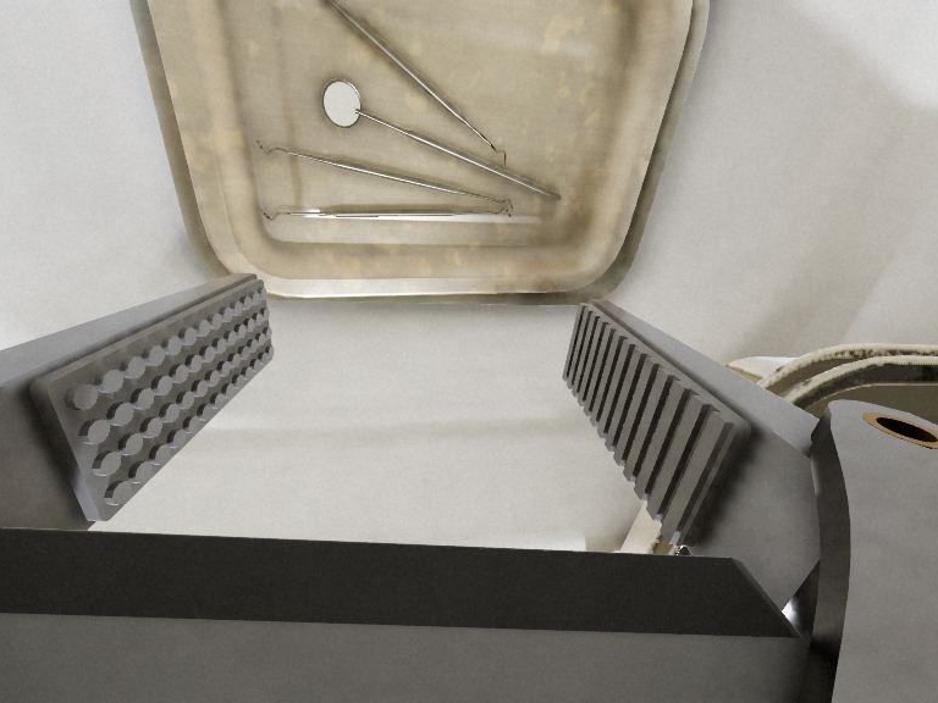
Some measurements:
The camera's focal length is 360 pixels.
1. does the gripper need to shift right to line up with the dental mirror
nope
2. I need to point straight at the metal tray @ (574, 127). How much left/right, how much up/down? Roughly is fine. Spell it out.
nine centimetres right, then seven centimetres up
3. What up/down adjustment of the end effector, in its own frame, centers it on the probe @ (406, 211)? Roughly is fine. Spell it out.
two centimetres up
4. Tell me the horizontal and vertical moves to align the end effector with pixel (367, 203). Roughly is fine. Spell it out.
four centimetres left, then three centimetres up
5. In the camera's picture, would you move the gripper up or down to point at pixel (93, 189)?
up
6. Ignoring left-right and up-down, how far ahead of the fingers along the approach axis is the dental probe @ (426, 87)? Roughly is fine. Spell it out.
thirteen centimetres
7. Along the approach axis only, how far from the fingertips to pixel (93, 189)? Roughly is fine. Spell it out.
eleven centimetres
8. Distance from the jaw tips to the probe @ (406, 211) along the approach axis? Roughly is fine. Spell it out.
fourteen centimetres
